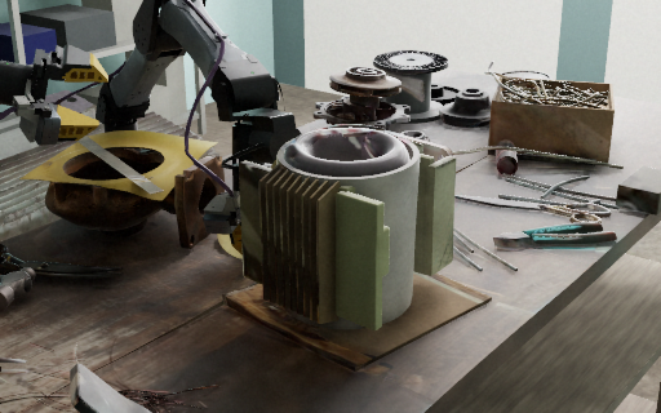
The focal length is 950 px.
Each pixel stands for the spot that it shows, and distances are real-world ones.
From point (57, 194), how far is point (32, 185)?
729 millimetres

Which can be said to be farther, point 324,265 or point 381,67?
point 381,67

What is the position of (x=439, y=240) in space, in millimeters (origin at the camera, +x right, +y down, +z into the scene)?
(145, 45, 1253)

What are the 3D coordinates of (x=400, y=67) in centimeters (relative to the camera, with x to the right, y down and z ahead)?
(15.1, -29.8, 203.0)

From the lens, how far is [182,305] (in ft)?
4.21

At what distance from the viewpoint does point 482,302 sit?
127.4 centimetres

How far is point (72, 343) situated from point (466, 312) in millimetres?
510

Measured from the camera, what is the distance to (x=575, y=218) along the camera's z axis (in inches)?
60.23

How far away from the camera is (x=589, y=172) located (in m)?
1.75

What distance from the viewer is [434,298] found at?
1.28 metres

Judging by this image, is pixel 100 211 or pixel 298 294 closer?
pixel 298 294

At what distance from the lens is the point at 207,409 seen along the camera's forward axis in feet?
3.46

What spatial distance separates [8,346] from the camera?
1185 millimetres

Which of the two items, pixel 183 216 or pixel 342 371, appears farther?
pixel 183 216

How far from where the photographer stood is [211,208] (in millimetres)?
1319

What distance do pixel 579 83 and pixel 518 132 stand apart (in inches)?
8.93

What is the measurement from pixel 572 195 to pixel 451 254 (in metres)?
0.45
